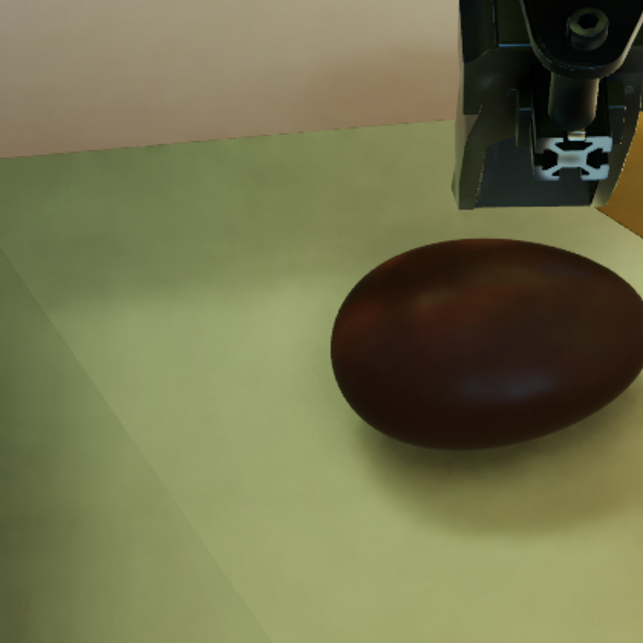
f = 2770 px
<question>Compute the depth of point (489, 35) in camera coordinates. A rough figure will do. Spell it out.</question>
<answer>Forty centimetres</answer>
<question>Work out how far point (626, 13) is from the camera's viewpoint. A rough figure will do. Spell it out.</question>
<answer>Thirty-eight centimetres</answer>
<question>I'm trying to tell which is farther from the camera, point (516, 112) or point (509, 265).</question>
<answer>Point (509, 265)</answer>
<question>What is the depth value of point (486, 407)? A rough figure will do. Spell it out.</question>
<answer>Fifty-one centimetres</answer>
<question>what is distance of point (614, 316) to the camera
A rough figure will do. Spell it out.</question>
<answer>Fifty-one centimetres</answer>
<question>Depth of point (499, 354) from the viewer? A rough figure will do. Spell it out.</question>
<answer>Fifty centimetres</answer>
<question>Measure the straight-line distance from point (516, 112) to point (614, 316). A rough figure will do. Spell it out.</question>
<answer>Eleven centimetres</answer>
